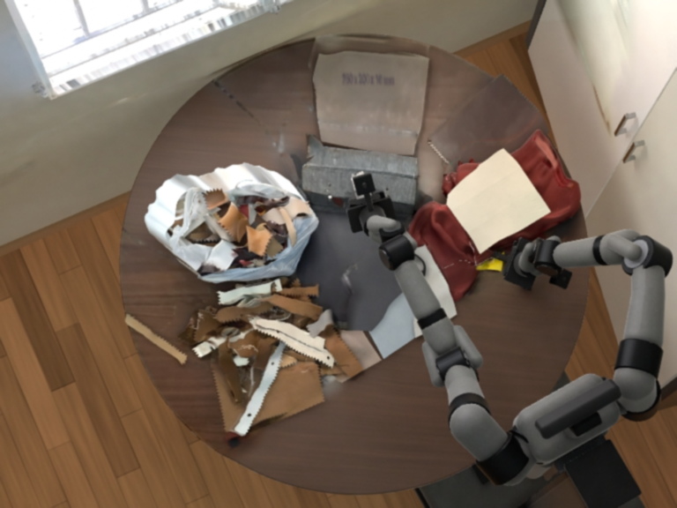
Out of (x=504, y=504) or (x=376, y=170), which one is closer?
(x=376, y=170)

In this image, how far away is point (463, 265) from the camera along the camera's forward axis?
177.83 inches

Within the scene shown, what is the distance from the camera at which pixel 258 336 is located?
4452 millimetres

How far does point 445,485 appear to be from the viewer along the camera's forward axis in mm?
5022

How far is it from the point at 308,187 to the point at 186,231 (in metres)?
0.303

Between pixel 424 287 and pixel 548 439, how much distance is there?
0.472 meters

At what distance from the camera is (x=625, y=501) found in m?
3.993

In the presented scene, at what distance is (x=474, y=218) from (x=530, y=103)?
322 millimetres

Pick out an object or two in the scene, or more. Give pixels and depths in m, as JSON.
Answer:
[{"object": "bluish grey leather sheet", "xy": [388, 340], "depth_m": 4.503}, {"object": "white plastic bag", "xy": [256, 184], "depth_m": 4.426}, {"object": "taupe leather sheet", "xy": [368, 94], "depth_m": 4.602}]

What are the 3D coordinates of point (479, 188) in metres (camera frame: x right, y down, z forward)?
(0.318, -0.149, 4.510)

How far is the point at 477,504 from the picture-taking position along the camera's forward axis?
5.014m

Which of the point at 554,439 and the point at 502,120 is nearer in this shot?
the point at 554,439

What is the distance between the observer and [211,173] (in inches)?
175.67

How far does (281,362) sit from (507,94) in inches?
32.21

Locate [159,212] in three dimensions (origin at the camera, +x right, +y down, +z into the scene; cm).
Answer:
(-39.7, -9.3, 440.3)

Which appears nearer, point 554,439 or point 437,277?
point 554,439

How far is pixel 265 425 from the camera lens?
4.459 m

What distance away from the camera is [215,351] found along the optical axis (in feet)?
14.731
